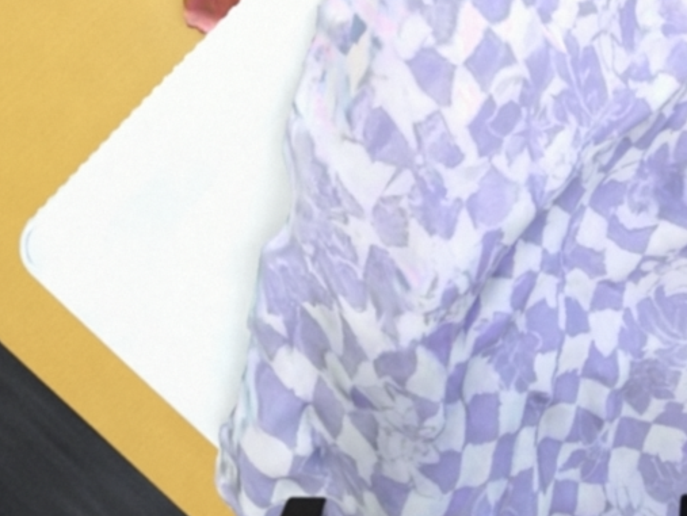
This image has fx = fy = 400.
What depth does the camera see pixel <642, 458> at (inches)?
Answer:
6.5 in
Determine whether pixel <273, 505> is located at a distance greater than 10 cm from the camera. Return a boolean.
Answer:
True
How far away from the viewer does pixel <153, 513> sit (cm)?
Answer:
138.1 cm
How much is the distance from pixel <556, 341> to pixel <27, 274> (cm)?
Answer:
40.3 cm
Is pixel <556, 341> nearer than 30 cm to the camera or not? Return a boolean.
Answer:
True
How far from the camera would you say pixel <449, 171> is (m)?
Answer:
0.107 m
